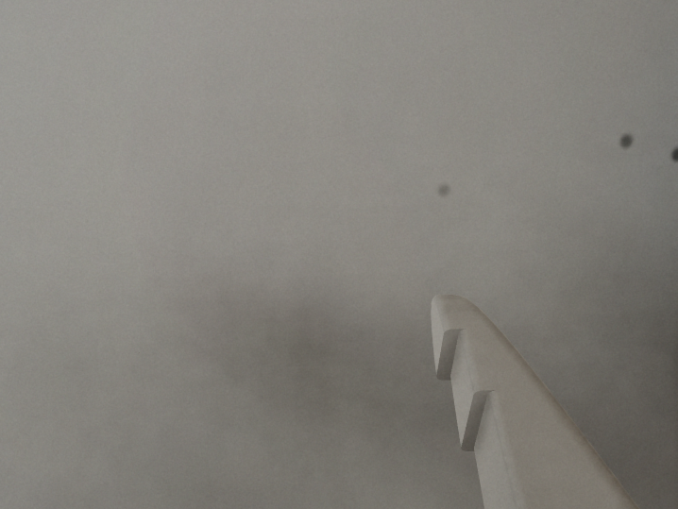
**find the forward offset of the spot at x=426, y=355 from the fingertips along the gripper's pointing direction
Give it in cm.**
About 5.3 cm

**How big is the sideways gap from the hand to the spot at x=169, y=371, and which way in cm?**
Left 4.0 cm

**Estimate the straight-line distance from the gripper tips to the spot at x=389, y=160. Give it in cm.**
About 8.6 cm

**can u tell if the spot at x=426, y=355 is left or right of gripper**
Right

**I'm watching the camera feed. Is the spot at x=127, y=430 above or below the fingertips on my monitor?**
Below

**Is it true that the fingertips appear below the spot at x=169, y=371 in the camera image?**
No

